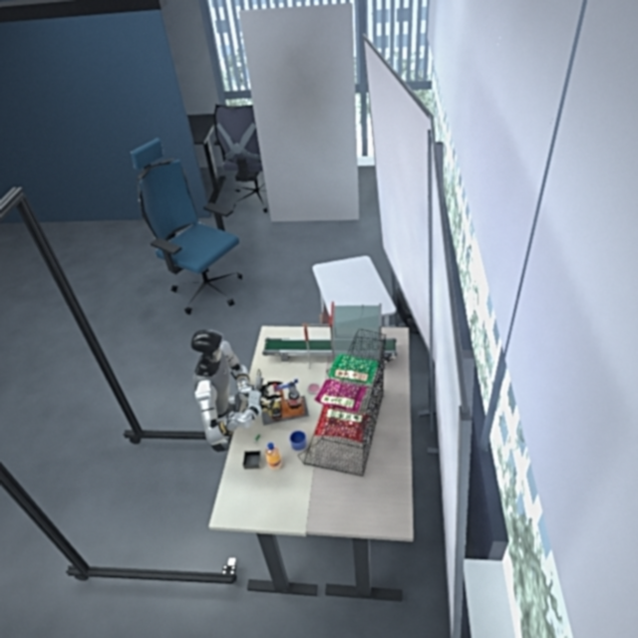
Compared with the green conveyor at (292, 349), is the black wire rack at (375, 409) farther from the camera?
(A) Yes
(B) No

B

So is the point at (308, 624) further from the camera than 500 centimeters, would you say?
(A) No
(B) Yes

A

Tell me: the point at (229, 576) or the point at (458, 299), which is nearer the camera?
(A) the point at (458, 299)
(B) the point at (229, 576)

B

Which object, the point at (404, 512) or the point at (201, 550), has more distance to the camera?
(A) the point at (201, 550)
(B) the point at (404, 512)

A

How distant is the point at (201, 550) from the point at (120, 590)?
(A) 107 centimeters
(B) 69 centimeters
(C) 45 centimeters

C

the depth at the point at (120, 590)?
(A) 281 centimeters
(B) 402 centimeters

A

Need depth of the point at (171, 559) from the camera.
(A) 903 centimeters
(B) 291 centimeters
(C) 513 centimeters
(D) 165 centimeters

B

